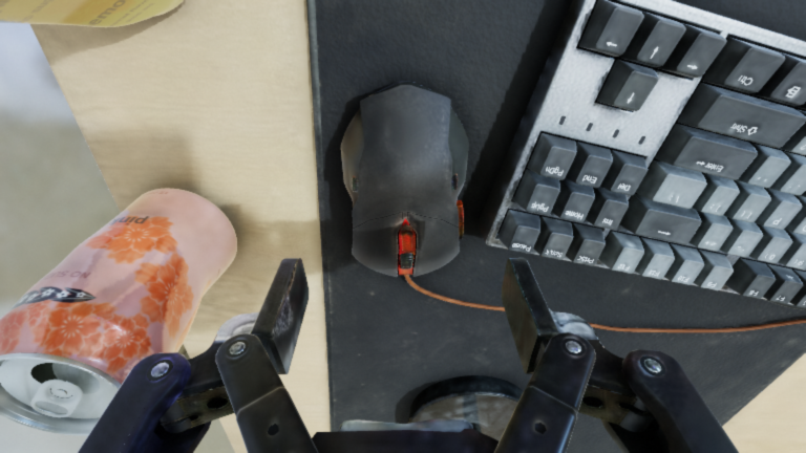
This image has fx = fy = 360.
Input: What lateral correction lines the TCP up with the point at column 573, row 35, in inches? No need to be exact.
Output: 3 in right.
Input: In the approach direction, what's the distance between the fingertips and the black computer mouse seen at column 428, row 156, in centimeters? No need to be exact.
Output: 4 cm.
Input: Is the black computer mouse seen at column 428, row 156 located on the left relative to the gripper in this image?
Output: No.
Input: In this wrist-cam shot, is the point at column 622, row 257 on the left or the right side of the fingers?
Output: Right.
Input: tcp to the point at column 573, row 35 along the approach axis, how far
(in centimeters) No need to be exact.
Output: 5 cm.
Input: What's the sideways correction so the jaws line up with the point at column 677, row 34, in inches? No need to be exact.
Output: 4 in right.
